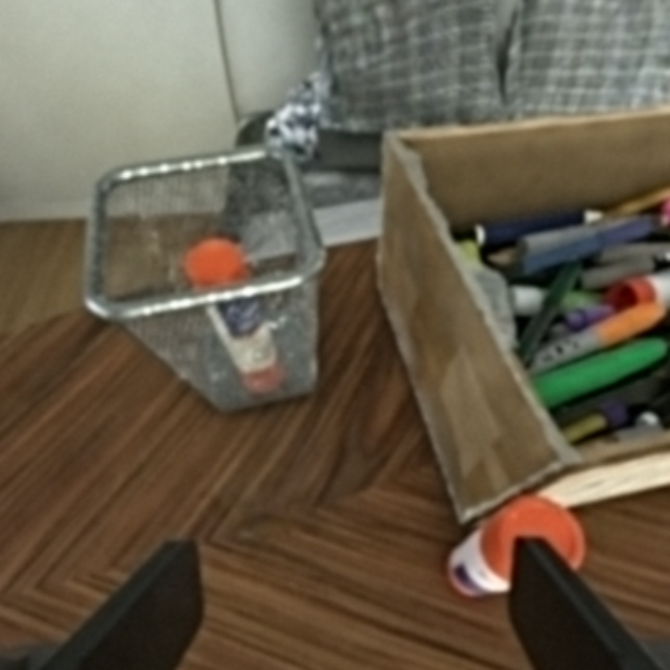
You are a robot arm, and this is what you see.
- Could you check which is nearer to the camera, the glue stick located at <469, 565> or the spot at pixel <92, 553>?
- Between the glue stick located at <469, 565> and the spot at pixel <92, 553>, the one that comes first in depth is the glue stick located at <469, 565>.
- Which is farther from the spot the photo was taken from, the highlighter located at <582, 381> or the spot at pixel <404, 432>?
- Seen from the camera, of the highlighter located at <582, 381> and the spot at pixel <404, 432> the further one is the spot at pixel <404, 432>.
- Let me know the depth of the spot at pixel <328, 203>.
- From where the picture was taken, the spot at pixel <328, 203> is about 1.291 m away.
- The highlighter located at <582, 381> and the glue stick located at <469, 565>: distance?
- The Euclidean distance from the highlighter located at <582, 381> to the glue stick located at <469, 565> measures 0.109 m.
- Check whether the spot at pixel <447, 454> lies at a greater depth than the spot at pixel <624, 176>.
- no
- Figure out whether the spot at pixel <589, 55> or the spot at pixel <418, 391> is nearer the camera.
- In the depth comparison of the spot at pixel <418, 391> and the spot at pixel <589, 55>, the closer one is the spot at pixel <418, 391>.
